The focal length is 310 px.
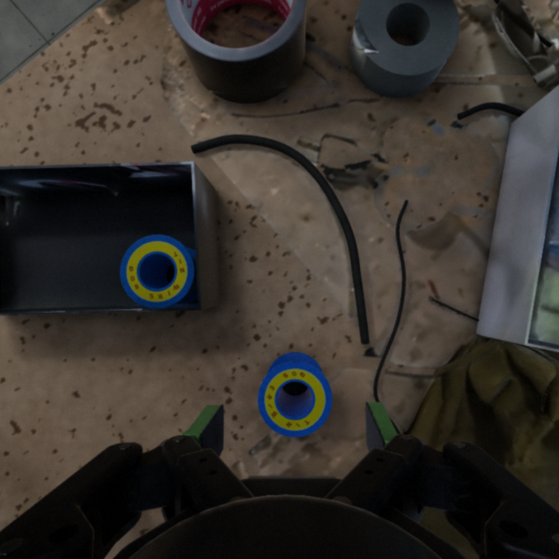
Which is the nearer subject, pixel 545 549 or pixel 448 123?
pixel 545 549

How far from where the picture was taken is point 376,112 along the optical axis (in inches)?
10.34

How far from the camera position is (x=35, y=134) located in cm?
27.8

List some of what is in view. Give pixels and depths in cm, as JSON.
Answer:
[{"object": "blue solder spool", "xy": [299, 423], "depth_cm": 21.0}, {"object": "black tray", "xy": [58, 216], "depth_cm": 27.1}]

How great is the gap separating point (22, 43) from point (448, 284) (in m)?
1.565

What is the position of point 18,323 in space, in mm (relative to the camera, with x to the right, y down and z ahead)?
(-212, 36, 271)

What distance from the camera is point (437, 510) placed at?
0.206 metres

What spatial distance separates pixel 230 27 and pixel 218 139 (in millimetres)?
102

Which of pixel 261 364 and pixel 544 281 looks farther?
pixel 261 364

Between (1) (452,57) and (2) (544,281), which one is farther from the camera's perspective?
(1) (452,57)

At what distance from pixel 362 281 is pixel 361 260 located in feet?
0.057

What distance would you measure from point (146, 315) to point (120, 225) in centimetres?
7.7

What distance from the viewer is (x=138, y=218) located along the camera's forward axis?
0.876 ft

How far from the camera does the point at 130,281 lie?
21.8 cm

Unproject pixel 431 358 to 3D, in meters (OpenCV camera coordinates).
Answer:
(0.126, 0.065, 0.251)

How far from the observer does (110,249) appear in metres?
0.267

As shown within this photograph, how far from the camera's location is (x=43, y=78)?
0.917 ft

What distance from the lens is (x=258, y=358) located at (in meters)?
0.259
